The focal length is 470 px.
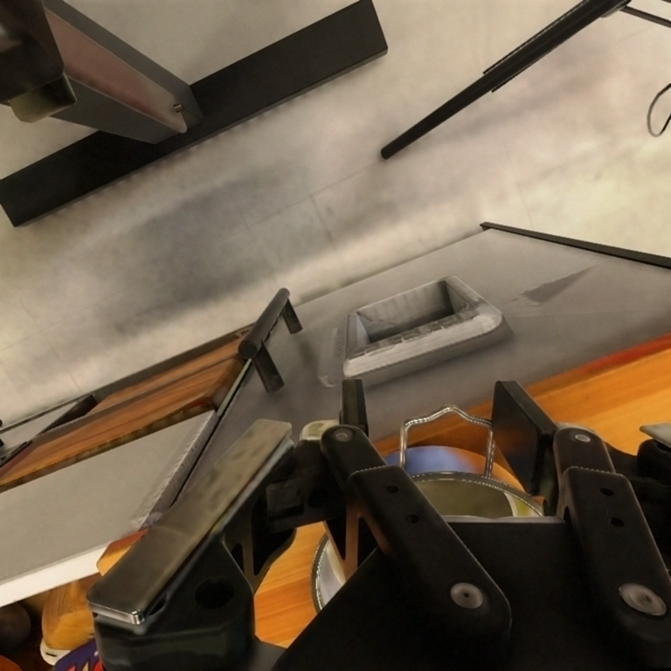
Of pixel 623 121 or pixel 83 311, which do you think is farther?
pixel 83 311

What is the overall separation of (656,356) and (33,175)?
0.802 m

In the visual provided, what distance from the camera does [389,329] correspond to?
0.452 metres

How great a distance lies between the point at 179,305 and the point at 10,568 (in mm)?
556

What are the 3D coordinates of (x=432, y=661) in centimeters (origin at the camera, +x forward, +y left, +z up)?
(6.6, -1.4, -4.6)

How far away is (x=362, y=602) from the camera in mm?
76

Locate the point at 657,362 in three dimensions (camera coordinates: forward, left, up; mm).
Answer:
(185, -126, -10)

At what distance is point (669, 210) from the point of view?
715 millimetres

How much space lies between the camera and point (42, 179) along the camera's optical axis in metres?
0.695

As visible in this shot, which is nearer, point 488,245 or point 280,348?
point 280,348

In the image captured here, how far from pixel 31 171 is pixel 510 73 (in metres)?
0.663

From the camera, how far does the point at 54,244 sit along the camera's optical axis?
755 mm

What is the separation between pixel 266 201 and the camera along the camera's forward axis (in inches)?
28.63

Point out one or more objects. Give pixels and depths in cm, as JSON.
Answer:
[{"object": "light stand", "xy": [589, 7], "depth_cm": 42.0}]

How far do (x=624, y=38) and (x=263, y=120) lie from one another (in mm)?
516

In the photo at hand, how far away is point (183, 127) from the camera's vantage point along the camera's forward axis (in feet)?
0.757

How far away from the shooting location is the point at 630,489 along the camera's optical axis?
9.4cm

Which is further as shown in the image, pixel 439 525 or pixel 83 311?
pixel 83 311
